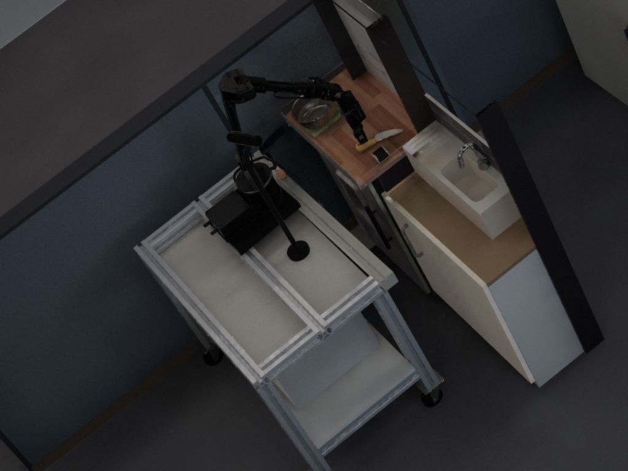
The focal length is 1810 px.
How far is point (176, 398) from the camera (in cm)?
509.0
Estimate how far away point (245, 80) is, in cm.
439.9
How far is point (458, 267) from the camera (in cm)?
441.9
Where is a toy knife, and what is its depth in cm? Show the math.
Location: (386, 135)
Edge pixels: (356, 148), (397, 128)
Apparent size = sqrt((397 - 356)**2 + (148 - 128)**2) = 46 px
Actual size ~ 11.9 cm
Distance = focal length * actual size / apparent size = 1810 * 11.9 / 46 = 468.2 cm
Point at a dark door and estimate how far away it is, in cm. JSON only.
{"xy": [394, 245], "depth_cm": 488.0}
